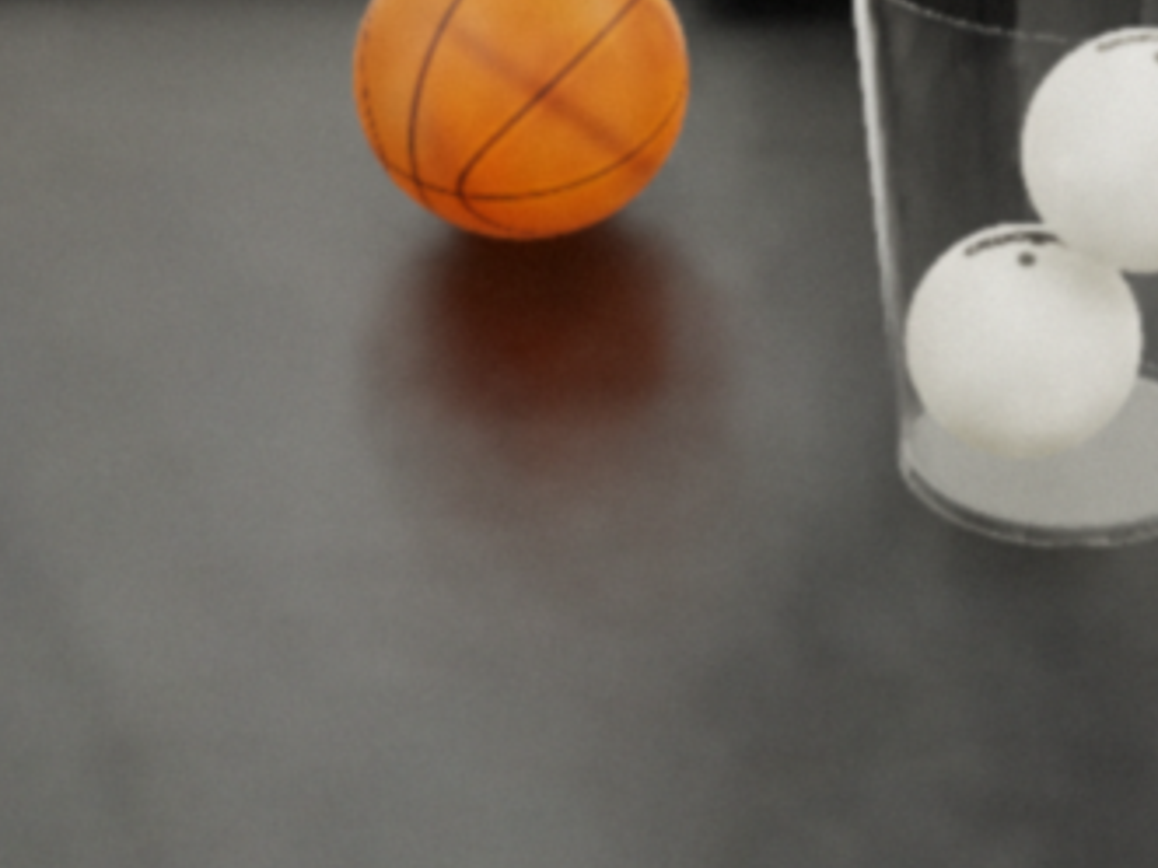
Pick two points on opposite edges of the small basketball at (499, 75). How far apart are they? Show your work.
Actual size ≈ 6.3 cm
Edge pixels: (354, 75), (689, 75)
Apparent size = 689 - 354 = 335 px
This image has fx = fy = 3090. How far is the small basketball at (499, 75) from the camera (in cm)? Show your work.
Distance from the camera = focal length × actual size / apparent size = 3090 × 6.3 / 335 = 58.1 cm
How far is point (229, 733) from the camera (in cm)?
47.3
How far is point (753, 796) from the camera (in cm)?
45.6
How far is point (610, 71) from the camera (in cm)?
57.0
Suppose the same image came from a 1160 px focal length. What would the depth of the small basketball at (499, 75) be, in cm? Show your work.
Distance from the camera = focal length × actual size / apparent size = 1160 × 6.3 / 335 = 21.8 cm
